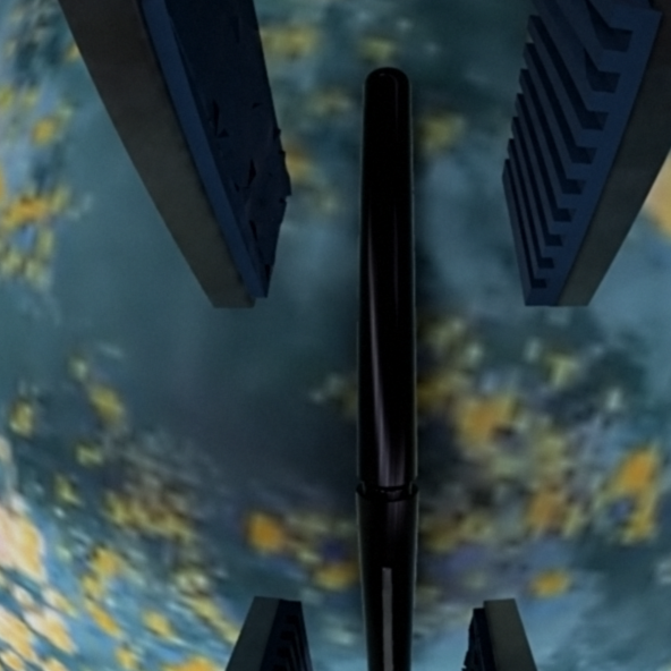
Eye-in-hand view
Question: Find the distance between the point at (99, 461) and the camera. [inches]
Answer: 4.4 in

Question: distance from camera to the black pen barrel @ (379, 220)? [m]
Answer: 0.086 m

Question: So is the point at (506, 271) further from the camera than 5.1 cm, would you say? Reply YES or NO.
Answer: YES

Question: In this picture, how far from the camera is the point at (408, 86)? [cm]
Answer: 8.6 cm

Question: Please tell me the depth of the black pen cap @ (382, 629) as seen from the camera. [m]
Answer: 0.094 m

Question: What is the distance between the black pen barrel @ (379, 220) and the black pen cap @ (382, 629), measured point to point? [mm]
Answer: 83 mm

